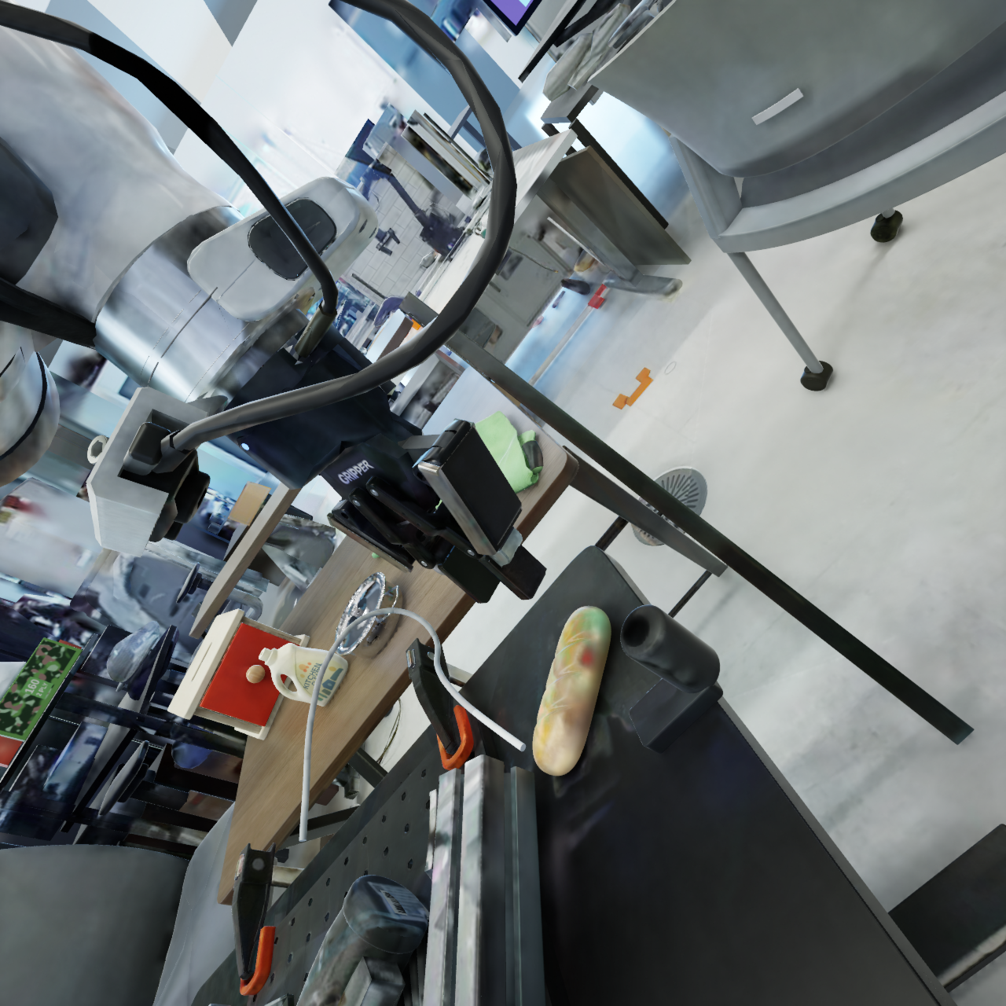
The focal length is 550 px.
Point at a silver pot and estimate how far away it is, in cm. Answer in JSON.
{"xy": [370, 637], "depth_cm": 58.9}
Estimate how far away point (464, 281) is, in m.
0.122
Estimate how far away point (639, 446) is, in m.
1.626
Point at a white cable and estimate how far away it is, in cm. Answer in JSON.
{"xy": [307, 758], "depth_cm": 29.3}
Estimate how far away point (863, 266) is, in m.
1.294
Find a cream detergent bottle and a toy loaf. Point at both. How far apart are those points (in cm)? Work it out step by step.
Cream detergent bottle: at (301, 673), depth ≈ 62.2 cm
Toy loaf: at (559, 746), depth ≈ 30.4 cm
Difference in the image plane ≈ 26.6 cm
Depth difference = 62.2 - 30.4 = 31.8 cm
Distance = sqrt(difference in the image plane^2 + depth difference^2) = sqrt(26.6^2 + 31.8^2) = 41.5 cm
